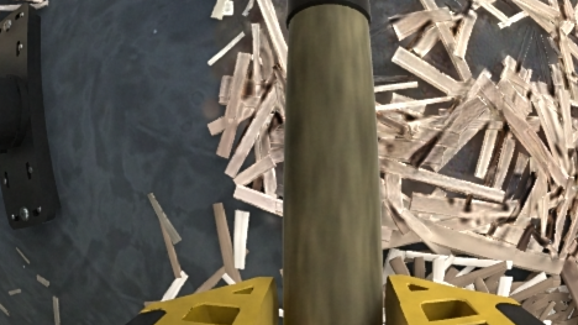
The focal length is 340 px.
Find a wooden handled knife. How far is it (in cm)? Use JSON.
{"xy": [337, 132], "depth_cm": 8.3}
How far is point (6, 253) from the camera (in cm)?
21.8
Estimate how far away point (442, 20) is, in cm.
20.7
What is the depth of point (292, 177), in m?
0.084
